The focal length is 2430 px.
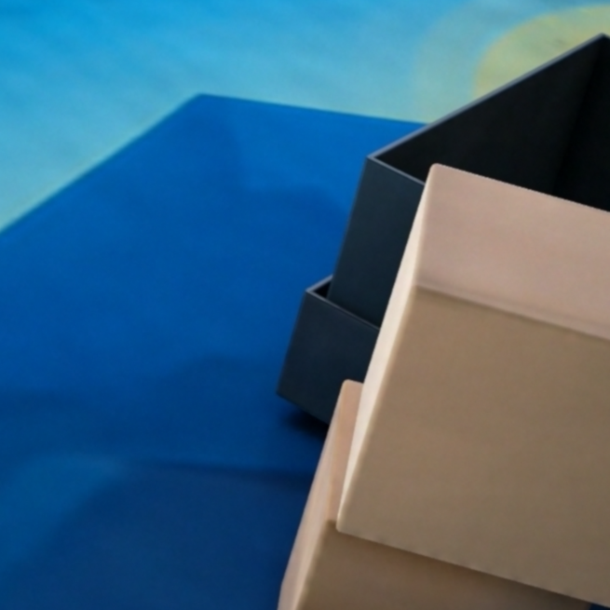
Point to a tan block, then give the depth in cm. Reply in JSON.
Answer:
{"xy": [563, 324], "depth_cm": 47.2}

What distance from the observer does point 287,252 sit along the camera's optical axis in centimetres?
73.0

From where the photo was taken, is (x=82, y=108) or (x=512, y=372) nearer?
(x=512, y=372)

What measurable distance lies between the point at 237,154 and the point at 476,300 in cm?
31.7

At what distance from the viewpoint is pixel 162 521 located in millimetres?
590

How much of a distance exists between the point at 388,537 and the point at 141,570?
0.094 m

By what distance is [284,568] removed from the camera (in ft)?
1.926

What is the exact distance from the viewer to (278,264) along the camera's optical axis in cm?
72.2

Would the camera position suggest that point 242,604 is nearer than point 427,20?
Yes

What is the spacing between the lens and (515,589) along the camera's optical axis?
505 mm

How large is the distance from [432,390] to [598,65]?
271mm

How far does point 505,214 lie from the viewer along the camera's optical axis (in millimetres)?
508

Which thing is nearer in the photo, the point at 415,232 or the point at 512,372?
the point at 512,372

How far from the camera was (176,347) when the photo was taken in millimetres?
665

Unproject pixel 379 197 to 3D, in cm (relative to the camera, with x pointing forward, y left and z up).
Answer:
(61.1, -1.9, 2.7)

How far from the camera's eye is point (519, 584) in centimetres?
50.4

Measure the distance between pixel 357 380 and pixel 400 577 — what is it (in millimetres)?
129

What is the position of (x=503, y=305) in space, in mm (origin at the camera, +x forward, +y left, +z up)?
(472, -39, 0)
